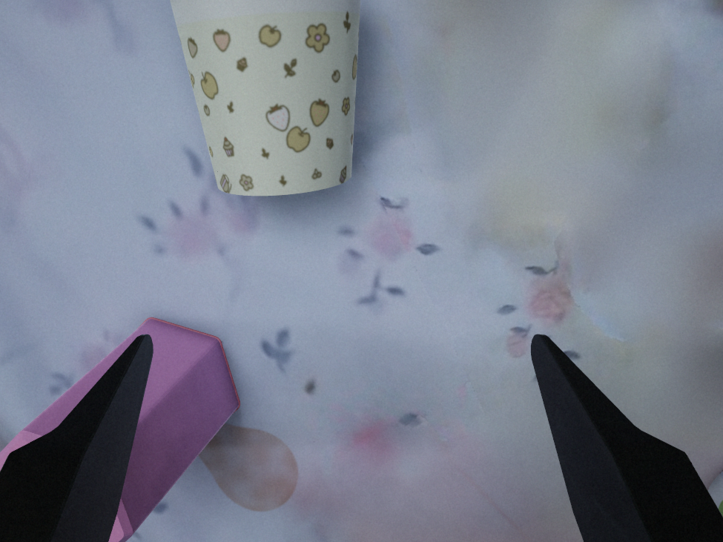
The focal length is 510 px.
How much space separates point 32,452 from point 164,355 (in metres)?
0.143

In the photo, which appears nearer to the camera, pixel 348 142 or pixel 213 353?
pixel 348 142

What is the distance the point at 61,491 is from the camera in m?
0.076

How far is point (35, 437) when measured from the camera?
0.155 m

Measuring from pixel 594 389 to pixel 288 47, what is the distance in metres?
0.126

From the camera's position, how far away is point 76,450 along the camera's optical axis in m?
0.081

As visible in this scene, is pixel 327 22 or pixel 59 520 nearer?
pixel 59 520

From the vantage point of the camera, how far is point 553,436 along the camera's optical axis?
108 millimetres

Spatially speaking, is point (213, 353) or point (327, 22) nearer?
point (327, 22)

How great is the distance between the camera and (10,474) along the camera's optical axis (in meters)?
0.077

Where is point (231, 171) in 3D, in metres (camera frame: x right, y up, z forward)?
(-0.046, 0.035, 0.178)

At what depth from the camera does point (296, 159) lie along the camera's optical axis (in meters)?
0.174

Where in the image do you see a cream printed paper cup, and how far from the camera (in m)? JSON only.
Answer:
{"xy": [259, 44], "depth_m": 0.155}

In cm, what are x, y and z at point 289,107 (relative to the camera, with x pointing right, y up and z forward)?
(-2.4, 5.3, 16.5)

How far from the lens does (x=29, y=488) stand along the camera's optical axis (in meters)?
0.076

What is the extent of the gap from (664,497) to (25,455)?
100mm

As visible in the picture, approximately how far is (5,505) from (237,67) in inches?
5.17

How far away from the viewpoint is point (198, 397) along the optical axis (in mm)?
217
